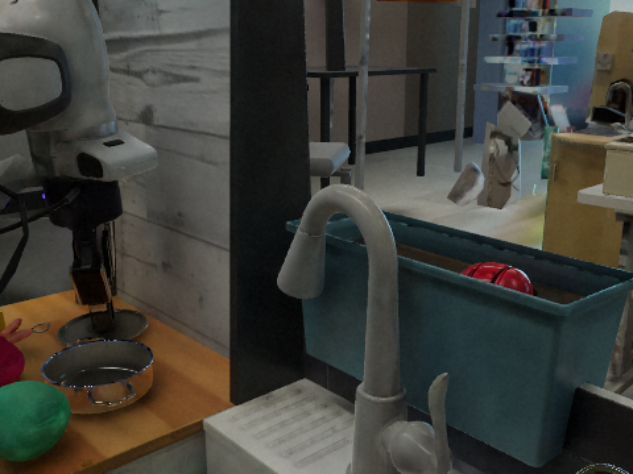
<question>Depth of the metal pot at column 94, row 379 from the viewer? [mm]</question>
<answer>675 mm</answer>
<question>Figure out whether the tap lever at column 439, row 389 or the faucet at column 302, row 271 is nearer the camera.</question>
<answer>the tap lever</answer>
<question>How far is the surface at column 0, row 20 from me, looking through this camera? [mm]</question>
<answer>606 mm</answer>
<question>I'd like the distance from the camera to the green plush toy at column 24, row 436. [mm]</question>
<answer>522 mm</answer>
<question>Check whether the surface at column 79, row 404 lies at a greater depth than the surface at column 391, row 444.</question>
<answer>yes</answer>
